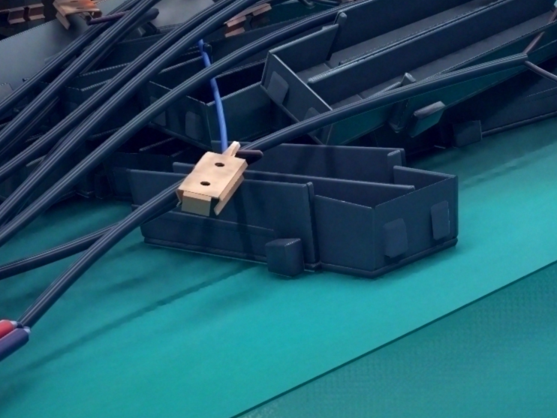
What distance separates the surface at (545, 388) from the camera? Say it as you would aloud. Seven hundred ninety-eight millimetres
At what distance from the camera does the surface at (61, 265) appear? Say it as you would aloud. One thousand fourteen millimetres
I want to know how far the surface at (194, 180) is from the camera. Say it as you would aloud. Nine hundred twenty-five millimetres
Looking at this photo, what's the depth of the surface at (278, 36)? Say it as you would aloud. One thousand seventy-one millimetres
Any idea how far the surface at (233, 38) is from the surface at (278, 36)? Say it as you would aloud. Thirty-seven millimetres
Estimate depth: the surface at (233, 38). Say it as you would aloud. One thousand one hundred three millimetres
